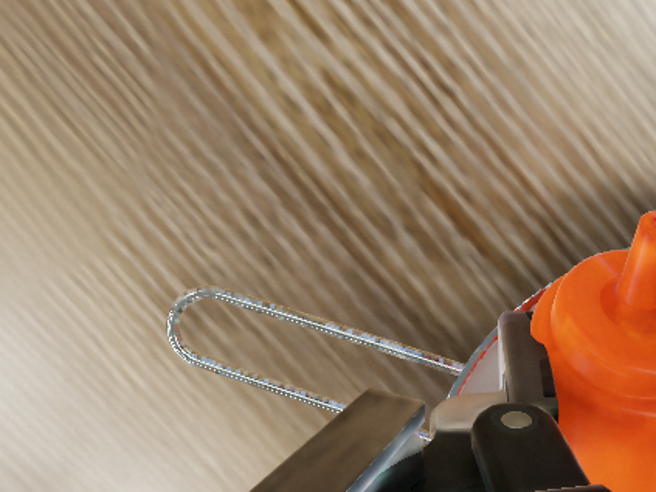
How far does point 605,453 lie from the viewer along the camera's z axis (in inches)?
5.83

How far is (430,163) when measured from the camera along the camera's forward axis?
0.732ft

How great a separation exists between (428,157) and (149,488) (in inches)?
4.87

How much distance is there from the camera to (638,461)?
0.148 meters

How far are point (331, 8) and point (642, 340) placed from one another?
0.113m

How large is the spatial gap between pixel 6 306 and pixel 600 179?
0.159m

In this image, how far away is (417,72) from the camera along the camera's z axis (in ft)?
0.705

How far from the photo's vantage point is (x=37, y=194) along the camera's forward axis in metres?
0.240

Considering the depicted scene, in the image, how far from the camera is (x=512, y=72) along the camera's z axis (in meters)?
0.212

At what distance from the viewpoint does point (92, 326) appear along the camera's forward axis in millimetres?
253

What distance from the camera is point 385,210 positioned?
22.9cm

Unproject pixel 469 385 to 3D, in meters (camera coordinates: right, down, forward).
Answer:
(0.034, 0.033, 0.219)

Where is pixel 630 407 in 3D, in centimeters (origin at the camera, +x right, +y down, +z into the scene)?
(4.8, 2.5, 14.0)

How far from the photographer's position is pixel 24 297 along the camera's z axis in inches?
9.91

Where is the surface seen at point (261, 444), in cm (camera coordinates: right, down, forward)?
(-1.7, 5.3, 26.0)
